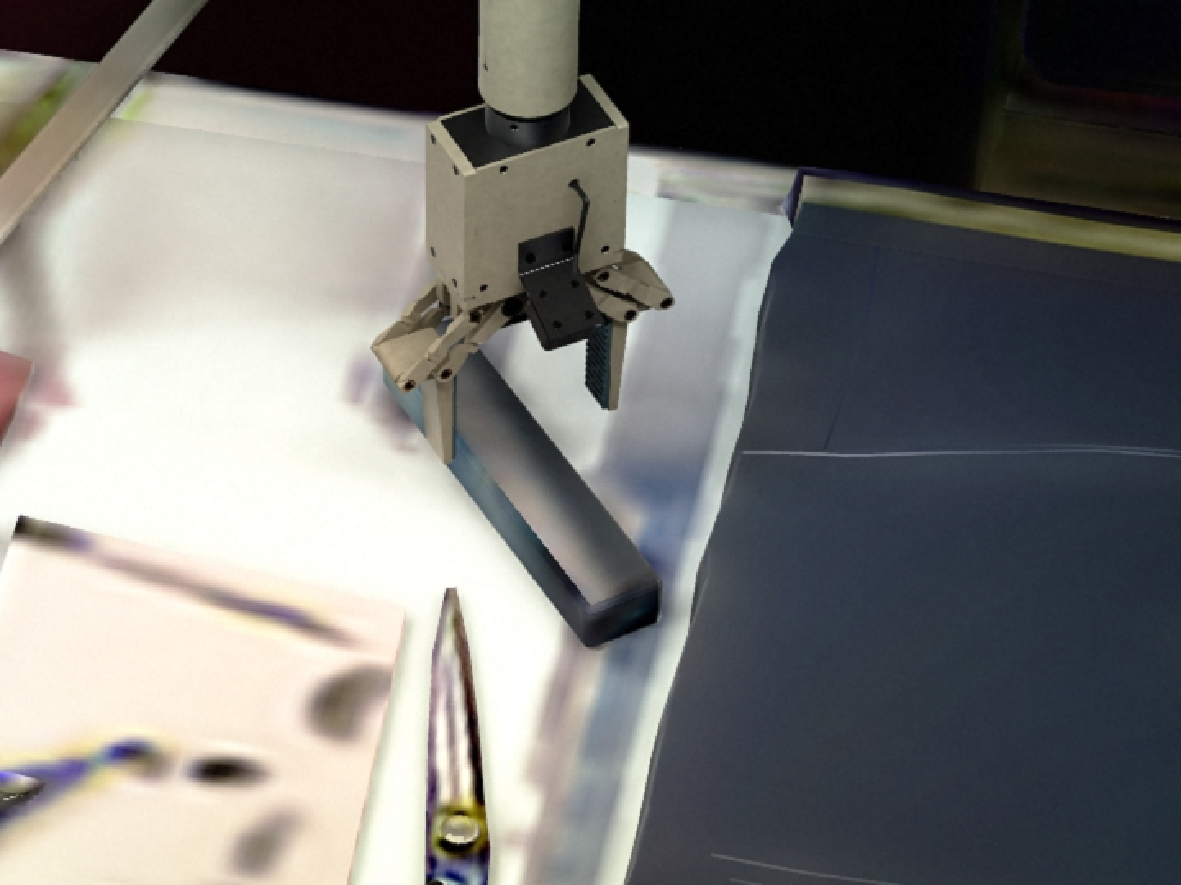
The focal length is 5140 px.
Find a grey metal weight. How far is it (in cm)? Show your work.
Location: (508, 441)
Endpoints: (501, 536), (579, 475)
Span in pixels = √((579 - 501)² + (536 - 475)²) = 99 px
Physical span ≈ 4.7 cm
Depth = focal length · physical span / span in pixels = 5140 · 4.7 / 99 = 244.0 cm
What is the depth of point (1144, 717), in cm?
232.4
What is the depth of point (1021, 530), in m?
2.409
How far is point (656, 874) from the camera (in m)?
2.261
